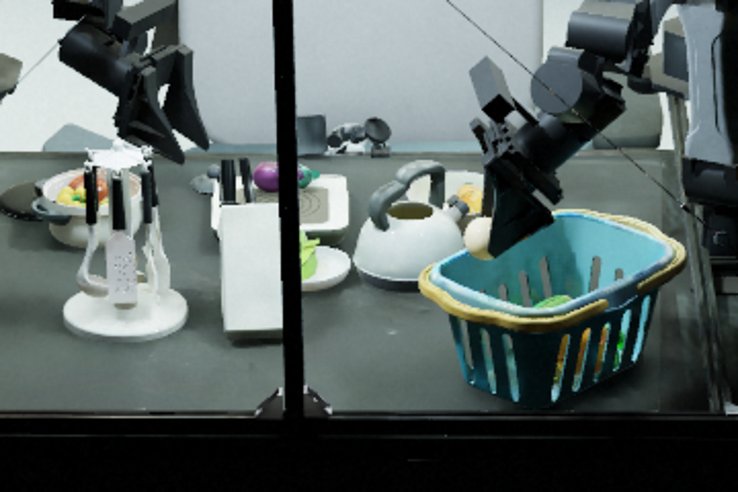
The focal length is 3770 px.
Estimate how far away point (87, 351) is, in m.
4.092
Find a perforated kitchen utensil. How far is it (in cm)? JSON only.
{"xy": [113, 275], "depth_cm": 410.8}
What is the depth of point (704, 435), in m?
3.840
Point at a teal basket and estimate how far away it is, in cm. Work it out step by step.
Position in the image: (595, 234)
Edges: (457, 352), (678, 242)
Apparent size = sqrt((678 - 457)**2 + (352 - 242)**2) = 247 px
True size ~ 26.0 cm
Depth = focal length * true size / apparent size = 3770 * 26.0 / 247 = 396.8 cm
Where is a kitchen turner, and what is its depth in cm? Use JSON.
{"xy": [146, 210], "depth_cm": 409.1}
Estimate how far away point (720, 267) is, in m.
4.190
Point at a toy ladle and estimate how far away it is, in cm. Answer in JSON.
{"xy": [93, 285], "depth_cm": 411.1}
